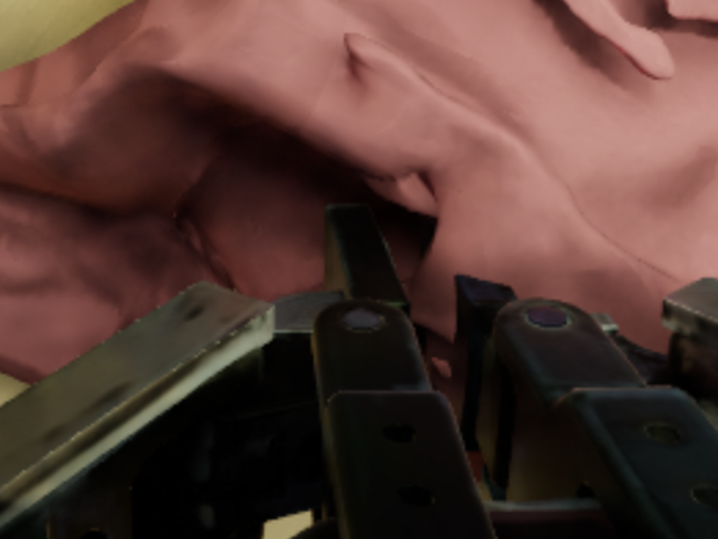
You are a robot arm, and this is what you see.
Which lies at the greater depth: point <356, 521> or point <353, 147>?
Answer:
point <353, 147>
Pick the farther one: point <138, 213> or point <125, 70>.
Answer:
point <138, 213>
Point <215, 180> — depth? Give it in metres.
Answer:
0.204
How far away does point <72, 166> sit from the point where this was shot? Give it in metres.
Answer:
0.186
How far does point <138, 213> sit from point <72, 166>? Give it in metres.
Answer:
0.039
